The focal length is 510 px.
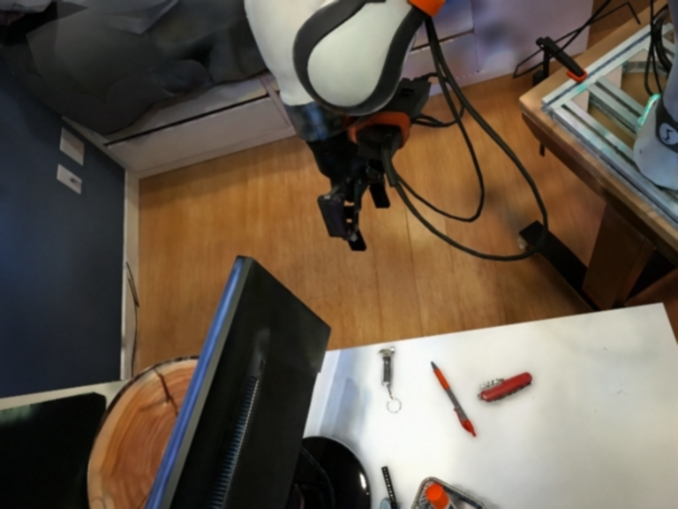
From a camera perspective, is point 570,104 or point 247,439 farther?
point 570,104

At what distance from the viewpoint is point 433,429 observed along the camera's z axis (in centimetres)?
88.5

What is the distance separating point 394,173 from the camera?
0.52m

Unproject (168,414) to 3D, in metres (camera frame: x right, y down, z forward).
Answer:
(-0.321, 0.301, 0.966)

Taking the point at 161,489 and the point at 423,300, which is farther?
the point at 423,300

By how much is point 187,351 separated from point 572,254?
1.39 metres

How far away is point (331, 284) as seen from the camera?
74.48 inches

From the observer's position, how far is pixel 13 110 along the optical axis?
5.903 ft

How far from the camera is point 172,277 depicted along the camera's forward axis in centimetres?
213.2

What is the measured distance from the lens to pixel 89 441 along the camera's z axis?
1083mm

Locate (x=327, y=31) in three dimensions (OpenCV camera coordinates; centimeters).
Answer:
(-0.9, -18.4, 42.4)

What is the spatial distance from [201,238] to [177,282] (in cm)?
20.9

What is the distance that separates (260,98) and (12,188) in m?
0.93

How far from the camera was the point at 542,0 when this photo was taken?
1737mm

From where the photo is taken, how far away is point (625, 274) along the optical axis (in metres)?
1.14

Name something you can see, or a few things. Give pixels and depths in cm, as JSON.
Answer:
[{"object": "hammer multitool", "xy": [384, 377], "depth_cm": 93.1}, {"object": "red pocket knife", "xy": [518, 379], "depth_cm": 85.9}]

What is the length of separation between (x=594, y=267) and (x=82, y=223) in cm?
176.5

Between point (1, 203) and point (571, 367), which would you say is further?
point (1, 203)
